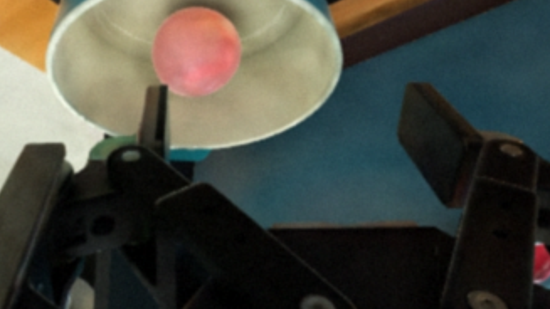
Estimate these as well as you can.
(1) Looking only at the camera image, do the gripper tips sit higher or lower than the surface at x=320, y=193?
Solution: higher
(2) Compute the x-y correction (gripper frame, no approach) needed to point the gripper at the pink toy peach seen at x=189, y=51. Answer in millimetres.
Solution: left 31 millimeters, down 11 millimeters
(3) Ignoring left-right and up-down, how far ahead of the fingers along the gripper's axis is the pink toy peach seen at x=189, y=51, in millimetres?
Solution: ~65 millimeters
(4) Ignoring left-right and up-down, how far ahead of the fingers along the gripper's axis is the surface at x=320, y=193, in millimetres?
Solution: ~50 millimeters
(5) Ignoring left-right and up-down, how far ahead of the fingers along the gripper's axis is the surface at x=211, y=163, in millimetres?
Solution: ~108 millimeters
